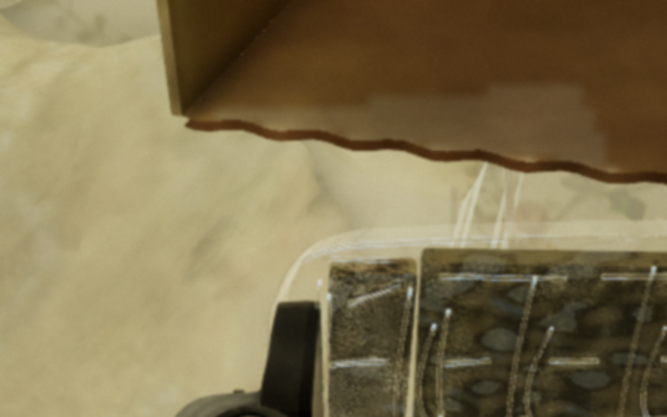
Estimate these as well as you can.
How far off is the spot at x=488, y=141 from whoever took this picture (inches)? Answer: 6 in
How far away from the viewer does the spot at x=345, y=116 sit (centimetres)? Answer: 15 cm
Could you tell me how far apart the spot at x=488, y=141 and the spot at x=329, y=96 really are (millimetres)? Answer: 28 mm
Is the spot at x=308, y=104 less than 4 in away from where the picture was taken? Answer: no
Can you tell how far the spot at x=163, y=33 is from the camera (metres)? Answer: 0.15 m
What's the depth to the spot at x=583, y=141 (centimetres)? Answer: 15 cm
